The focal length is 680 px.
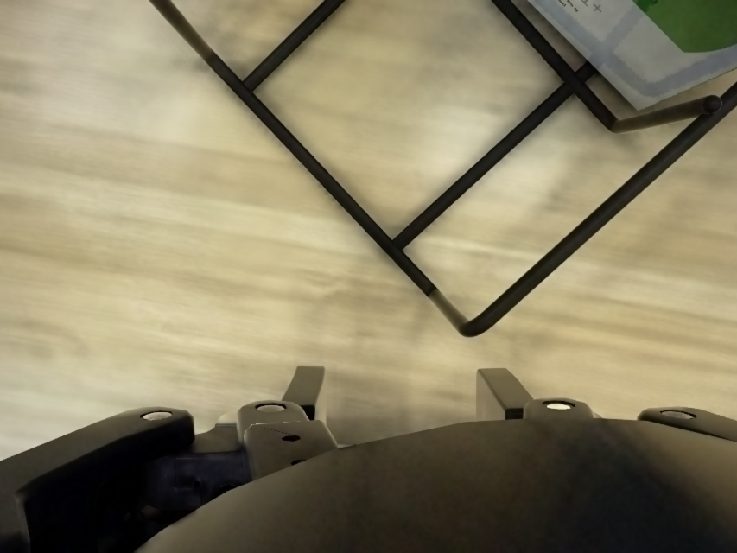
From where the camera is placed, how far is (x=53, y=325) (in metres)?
0.191

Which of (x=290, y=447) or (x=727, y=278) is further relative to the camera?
(x=727, y=278)

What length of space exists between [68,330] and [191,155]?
60mm

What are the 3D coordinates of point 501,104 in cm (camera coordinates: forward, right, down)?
(18.7, 3.6, -4.7)

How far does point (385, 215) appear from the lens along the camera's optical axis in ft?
0.620

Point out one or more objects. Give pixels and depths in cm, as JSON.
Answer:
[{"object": "black wire rack", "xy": [623, 196], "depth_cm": 13.8}]

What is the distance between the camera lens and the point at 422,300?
191 millimetres

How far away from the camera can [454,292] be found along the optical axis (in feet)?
0.626

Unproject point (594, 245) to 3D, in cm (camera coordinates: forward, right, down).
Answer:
(19.0, 6.3, -0.8)

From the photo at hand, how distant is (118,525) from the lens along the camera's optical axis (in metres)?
0.107

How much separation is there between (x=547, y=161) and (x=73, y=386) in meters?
0.147

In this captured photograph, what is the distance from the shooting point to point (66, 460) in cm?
9.3

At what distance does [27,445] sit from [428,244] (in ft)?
0.419

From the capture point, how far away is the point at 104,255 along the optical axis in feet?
0.622

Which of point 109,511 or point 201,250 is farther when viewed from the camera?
point 201,250

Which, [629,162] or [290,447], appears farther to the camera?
[629,162]

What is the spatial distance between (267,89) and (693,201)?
12.1cm

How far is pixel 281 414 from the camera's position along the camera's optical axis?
0.117 m
